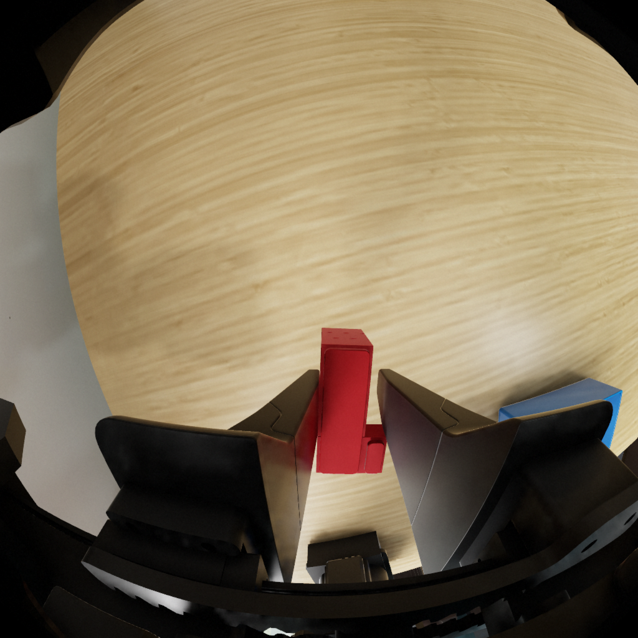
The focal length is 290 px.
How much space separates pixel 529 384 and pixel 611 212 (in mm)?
188

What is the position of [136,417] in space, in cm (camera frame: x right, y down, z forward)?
(-13.9, 7.5, 18.5)

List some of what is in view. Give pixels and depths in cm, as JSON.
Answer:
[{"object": "red toy brick", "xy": [356, 438], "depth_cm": 9.1}]

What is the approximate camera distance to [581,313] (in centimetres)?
17.5

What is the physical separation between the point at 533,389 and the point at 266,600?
0.779 feet

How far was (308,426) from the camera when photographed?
0.241ft

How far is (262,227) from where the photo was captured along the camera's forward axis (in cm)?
16.9

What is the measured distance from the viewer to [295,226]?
0.169m

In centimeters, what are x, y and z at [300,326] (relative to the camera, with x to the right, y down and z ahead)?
(-1.1, 0.4, 17.6)

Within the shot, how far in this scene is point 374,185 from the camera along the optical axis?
0.543 feet

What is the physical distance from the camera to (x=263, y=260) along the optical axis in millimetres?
171

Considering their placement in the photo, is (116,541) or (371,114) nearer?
(116,541)

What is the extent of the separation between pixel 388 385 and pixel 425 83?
20.9 centimetres

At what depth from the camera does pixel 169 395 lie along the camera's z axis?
18.3cm

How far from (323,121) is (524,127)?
162 mm

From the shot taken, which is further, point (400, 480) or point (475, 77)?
point (475, 77)

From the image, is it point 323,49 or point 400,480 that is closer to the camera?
point 400,480

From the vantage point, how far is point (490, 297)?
0.174m
